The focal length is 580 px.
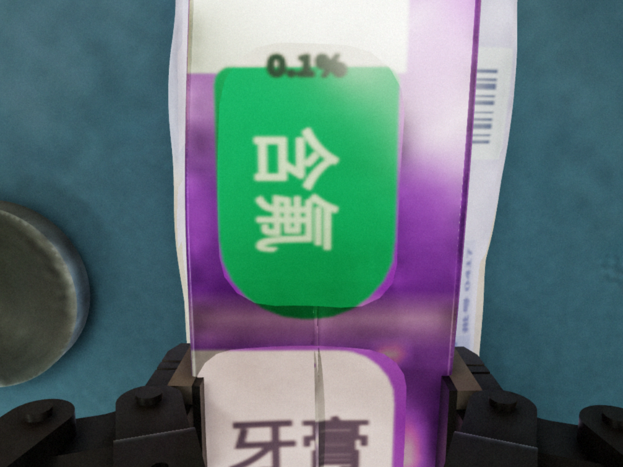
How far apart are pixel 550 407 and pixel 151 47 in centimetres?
25.7

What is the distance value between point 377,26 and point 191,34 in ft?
0.110

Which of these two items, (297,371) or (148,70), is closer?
(297,371)

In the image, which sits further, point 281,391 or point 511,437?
point 281,391

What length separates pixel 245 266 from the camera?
0.375 feet

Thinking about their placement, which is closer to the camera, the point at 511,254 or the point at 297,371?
the point at 297,371

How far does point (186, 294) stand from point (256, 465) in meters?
0.094

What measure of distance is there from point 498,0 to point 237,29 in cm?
10.7

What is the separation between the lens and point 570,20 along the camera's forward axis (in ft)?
0.824

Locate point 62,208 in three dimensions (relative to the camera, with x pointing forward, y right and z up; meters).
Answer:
(0.272, -0.117, 0.012)

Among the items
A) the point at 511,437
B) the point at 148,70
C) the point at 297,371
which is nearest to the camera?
the point at 511,437

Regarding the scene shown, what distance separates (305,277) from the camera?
0.375 ft

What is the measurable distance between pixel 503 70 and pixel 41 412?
0.506ft

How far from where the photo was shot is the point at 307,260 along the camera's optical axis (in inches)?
4.47

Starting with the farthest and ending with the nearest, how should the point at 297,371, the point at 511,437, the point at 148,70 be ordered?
the point at 148,70 → the point at 297,371 → the point at 511,437

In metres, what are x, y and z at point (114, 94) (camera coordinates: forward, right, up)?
(0.261, -0.089, 0.062)

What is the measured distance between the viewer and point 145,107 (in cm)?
26.2

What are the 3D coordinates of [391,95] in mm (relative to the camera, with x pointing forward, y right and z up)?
(106, 15, 25)

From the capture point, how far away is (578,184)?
26.6cm

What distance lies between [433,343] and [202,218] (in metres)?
0.053

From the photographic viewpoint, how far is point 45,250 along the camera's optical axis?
10.18 inches

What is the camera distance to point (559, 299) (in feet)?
0.913

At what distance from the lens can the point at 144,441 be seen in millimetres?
86
